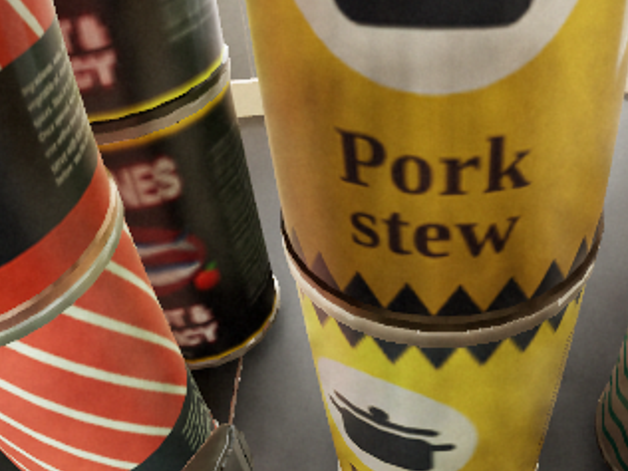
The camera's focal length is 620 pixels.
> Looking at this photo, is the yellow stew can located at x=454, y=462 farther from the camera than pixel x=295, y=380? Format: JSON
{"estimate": false}
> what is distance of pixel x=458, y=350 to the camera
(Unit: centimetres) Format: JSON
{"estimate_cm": 8.6}
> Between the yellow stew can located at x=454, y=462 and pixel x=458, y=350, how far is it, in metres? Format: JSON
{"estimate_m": 0.035}
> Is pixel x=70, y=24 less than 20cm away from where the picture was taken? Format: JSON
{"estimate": true}
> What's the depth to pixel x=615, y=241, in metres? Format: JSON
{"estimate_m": 0.211}
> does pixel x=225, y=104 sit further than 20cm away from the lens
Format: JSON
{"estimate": false}
